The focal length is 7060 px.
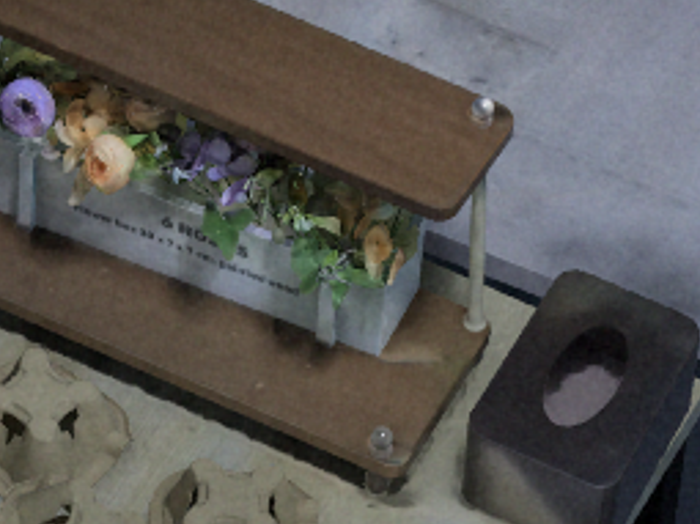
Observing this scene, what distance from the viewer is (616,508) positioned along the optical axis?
4.53 m

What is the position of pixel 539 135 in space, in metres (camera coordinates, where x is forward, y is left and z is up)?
(4.784, -0.128, 0.086)

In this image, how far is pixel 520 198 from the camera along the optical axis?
4748 millimetres

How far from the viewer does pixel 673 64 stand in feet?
15.85

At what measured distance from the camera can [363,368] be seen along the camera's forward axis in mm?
4592

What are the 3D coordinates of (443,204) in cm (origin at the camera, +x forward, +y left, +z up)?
(441.9, -5.8, 3.6)

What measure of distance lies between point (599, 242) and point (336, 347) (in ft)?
0.74

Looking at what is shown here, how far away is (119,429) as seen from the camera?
15.073ft

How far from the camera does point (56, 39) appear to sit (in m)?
4.49

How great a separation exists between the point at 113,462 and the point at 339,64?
12.05 inches

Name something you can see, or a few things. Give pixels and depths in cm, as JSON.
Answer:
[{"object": "brown wooden flower shelf", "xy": [424, 155], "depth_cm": 444.5}, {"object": "dark brown box", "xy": [569, 407], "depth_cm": 463.0}]

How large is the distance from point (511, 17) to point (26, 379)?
1.630ft

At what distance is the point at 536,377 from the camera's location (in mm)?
4554

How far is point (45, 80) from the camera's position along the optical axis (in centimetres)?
459.6

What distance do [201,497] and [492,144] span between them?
297 millimetres
